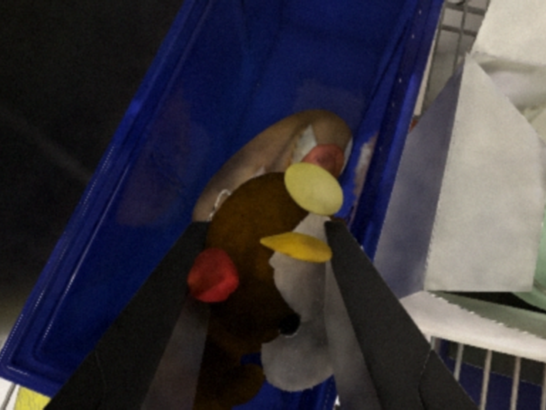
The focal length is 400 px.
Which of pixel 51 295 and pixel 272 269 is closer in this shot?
pixel 272 269

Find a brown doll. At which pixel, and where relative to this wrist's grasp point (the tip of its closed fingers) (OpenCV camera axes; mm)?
(269,214), offset (2, -5, -12)

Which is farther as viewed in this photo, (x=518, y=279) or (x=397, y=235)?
(x=397, y=235)

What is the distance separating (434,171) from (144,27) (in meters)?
0.20

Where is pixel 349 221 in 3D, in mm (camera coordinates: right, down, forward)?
(37, 8, 197)

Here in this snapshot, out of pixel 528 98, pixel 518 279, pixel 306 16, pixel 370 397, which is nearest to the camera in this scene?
pixel 370 397

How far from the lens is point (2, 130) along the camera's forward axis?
163mm

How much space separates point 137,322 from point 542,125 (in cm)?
22.8

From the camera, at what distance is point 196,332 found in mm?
78

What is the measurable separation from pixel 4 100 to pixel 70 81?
4.3cm

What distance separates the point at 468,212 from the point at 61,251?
0.580 ft

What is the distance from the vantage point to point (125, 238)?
0.21 metres

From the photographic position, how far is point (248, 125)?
343 mm

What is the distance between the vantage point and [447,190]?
17.8cm

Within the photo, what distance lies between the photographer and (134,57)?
0.26m

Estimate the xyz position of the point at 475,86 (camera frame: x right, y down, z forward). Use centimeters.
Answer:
(9.7, -5.7, 19.1)

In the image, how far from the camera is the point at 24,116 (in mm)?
182

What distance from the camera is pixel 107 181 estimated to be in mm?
190
